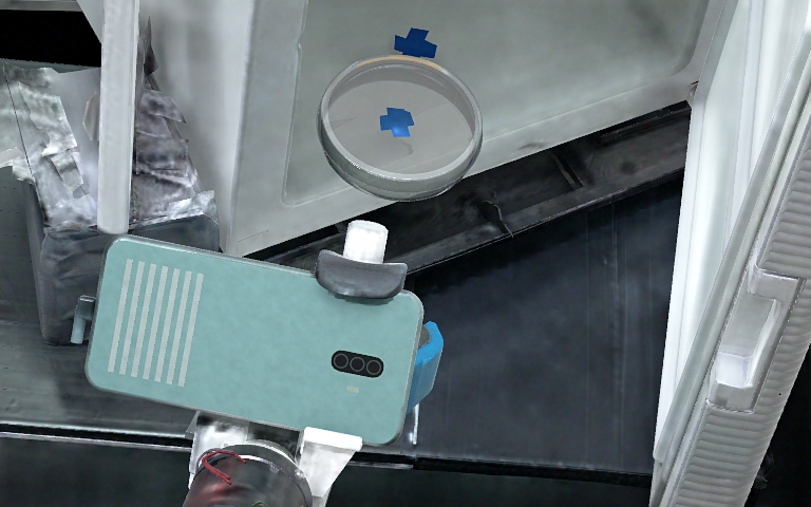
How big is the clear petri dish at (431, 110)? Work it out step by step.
Physical span ≈ 9.5 cm
Edges: (316, 124), (482, 124)
Span in pixels = 482 − 316 = 166 px
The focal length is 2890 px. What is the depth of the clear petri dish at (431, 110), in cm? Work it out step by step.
Depth = focal length × physical span / span in pixels = 2890 × 9.5 / 166 = 165.4 cm
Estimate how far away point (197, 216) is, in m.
1.567
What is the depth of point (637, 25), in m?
1.734
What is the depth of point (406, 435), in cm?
162.6
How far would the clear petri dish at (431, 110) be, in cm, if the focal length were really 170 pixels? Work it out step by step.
Depth = focal length × physical span / span in pixels = 170 × 9.5 / 166 = 9.7 cm
